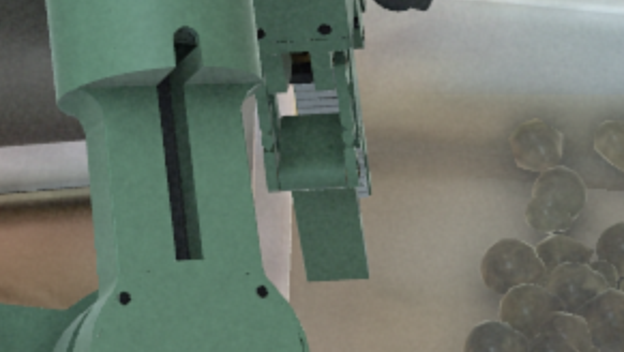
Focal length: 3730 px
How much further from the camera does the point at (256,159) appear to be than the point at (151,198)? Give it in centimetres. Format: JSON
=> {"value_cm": 44}
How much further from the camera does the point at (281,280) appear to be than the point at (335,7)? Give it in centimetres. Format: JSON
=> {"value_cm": 21}
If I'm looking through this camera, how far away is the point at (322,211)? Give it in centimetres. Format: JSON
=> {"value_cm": 137}
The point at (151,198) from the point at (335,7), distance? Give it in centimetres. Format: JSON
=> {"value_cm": 19}
